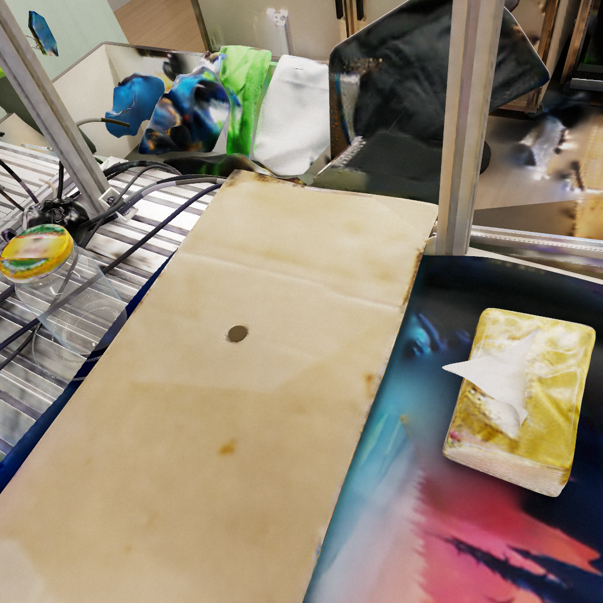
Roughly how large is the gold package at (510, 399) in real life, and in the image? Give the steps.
Real size ≈ 14.0 cm
Opposite edges: (496, 476), (526, 313)
Size in the image = sqrt((526 - 496)^2 + (476 - 313)^2) = 166 px
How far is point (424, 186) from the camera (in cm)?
84.1
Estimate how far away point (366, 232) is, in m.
0.575
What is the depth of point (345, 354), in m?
0.484
